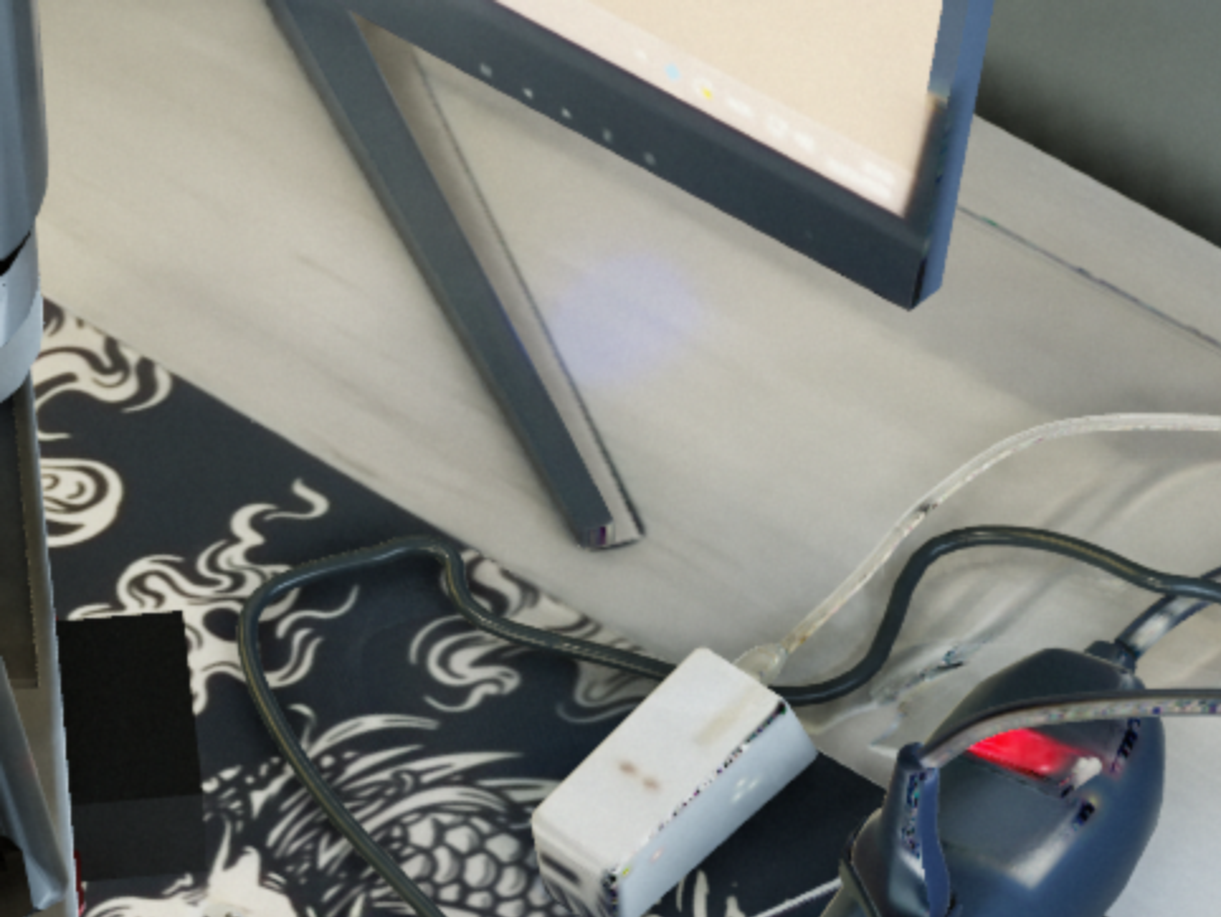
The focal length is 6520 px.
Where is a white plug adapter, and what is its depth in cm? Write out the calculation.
Pixel: (692, 746)
Edges: (558, 901), (769, 690)
Size in the image = sqrt((769 - 558)**2 + (901 - 690)**2) = 298 px
True size ~ 6.8 cm
Depth = focal length * true size / size in the image = 6520 * 6.8 / 298 = 148.8 cm
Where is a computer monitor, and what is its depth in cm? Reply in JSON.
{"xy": [809, 173], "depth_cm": 149.2}
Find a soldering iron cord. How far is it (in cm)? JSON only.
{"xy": [406, 885], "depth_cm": 148.1}
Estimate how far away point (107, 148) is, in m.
1.64
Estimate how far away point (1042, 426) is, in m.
1.56
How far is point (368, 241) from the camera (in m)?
1.62
